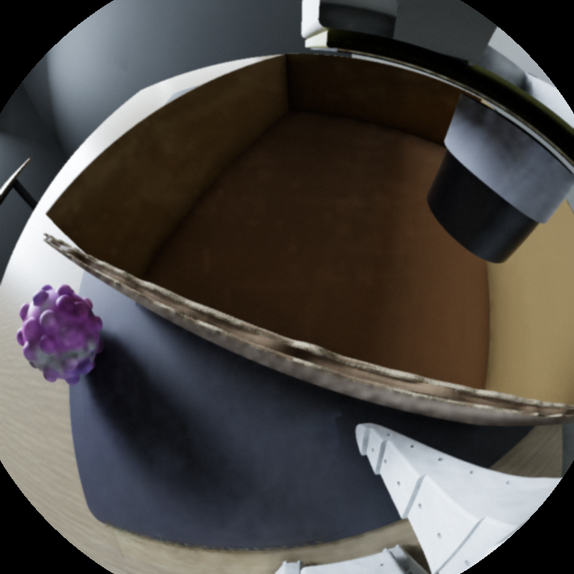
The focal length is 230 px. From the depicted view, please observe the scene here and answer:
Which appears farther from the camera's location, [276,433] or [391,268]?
[391,268]

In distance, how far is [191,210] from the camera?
16.5 centimetres

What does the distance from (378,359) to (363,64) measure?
29.3 cm

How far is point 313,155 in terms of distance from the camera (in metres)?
0.190

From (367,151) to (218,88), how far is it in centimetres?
15.0

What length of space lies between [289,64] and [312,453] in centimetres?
36.6

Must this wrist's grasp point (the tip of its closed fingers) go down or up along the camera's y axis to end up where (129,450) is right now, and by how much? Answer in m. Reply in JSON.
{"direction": "down", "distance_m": 0.047}

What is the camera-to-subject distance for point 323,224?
5.89 inches

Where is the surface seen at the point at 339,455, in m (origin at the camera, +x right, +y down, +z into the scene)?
(0.026, 0.084, 0.092)

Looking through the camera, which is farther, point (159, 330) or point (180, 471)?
point (159, 330)

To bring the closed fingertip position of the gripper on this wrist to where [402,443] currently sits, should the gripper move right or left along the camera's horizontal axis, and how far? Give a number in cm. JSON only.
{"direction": "right", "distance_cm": 2.3}

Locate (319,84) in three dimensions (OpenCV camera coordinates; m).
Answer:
(0.040, -0.247, 0.205)

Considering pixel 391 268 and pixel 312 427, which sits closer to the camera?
pixel 312 427

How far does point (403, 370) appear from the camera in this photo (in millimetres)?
105

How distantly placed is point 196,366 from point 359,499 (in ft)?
0.376

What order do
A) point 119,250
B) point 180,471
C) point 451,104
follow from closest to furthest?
1. point 180,471
2. point 119,250
3. point 451,104

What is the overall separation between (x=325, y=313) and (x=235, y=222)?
89mm

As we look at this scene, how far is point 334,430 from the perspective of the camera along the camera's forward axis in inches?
3.86

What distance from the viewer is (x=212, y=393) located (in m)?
0.110

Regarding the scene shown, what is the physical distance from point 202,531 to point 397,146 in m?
0.358

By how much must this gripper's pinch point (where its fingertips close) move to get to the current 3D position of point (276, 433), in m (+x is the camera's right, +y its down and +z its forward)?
(-0.015, 0.020, 0.027)

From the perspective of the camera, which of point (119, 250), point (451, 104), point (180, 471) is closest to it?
point (180, 471)

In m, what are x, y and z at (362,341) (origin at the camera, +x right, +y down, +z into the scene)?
(0.039, 0.028, 0.114)

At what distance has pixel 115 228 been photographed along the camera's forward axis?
10.5cm

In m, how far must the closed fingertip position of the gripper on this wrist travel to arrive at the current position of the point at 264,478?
0.051

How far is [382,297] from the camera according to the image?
0.406 feet

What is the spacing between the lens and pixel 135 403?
0.348 feet
